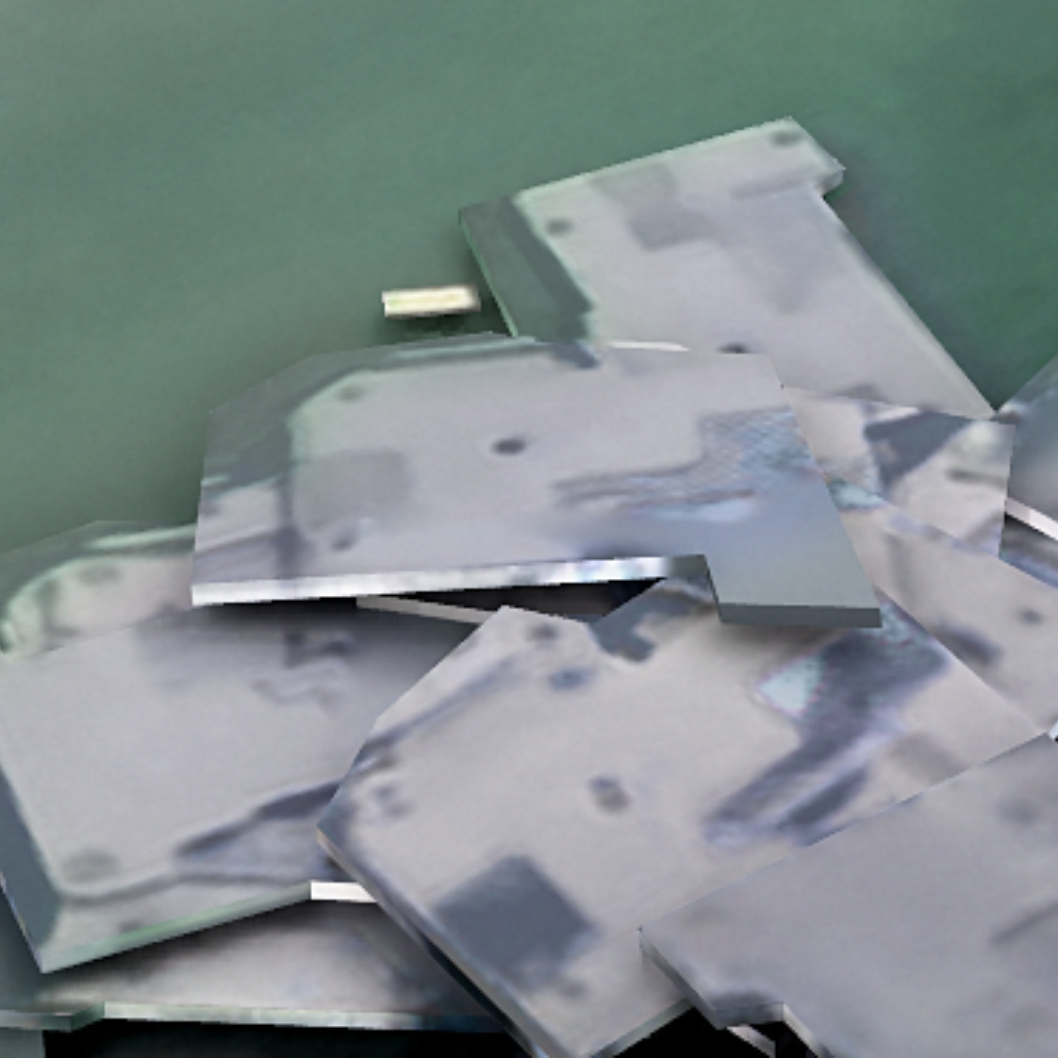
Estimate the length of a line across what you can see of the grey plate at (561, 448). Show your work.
Physical span ~ 5.2 cm
Edges: (203, 463), (825, 486)
Apparent span = sqrt((825 - 203)**2 + (486 - 463)**2) = 622 px
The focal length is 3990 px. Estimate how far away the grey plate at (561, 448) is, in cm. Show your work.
Distance = focal length * physical span / apparent span = 3990 * 5.2 / 622 = 33.4 cm
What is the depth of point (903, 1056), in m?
0.280
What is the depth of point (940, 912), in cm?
29.0
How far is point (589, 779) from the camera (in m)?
0.305
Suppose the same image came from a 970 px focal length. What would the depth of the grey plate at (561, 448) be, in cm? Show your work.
Distance = focal length * physical span / apparent span = 970 * 5.2 / 622 = 8.1 cm
